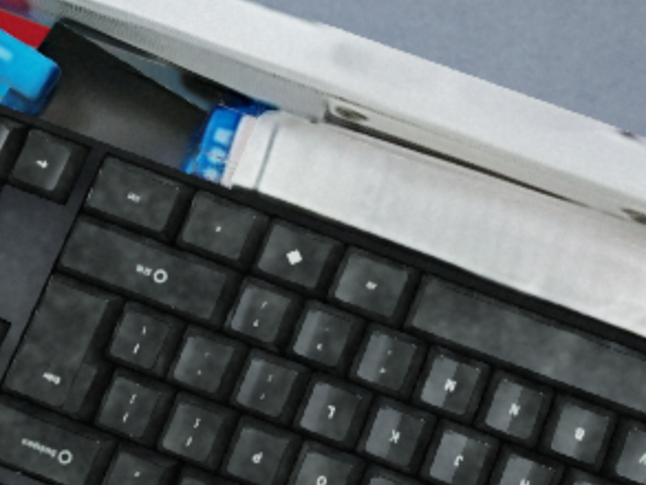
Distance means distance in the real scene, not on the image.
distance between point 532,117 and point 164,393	5.2 inches
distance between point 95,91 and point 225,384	4.3 inches
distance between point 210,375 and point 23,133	3.7 inches
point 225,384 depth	13.8 inches
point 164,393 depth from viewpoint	13.8 inches
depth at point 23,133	14.8 inches
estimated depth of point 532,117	13.9 inches
